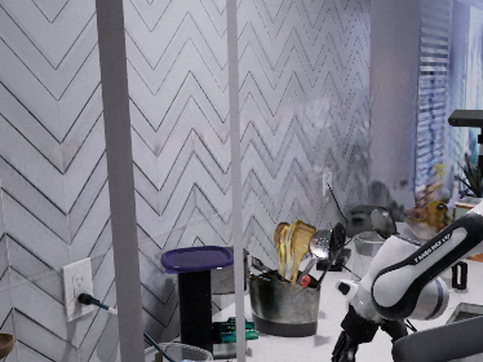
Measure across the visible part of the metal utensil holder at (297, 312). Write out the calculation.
True size: about 18.8 cm
Edges: (250, 303), (318, 307)
Size in the image = sqrt((318 - 250)^2 + (307 - 303)^2) = 68 px
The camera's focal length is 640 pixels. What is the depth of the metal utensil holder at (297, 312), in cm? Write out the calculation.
Distance from the camera = focal length * true size / size in the image = 640 * 18.8 / 68 = 176.9 cm
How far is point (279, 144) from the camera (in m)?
2.161
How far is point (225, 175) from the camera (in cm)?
187.1
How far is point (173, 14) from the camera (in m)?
1.590
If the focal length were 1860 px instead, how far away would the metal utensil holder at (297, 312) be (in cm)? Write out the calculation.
Distance from the camera = focal length * true size / size in the image = 1860 * 18.8 / 68 = 514.2 cm
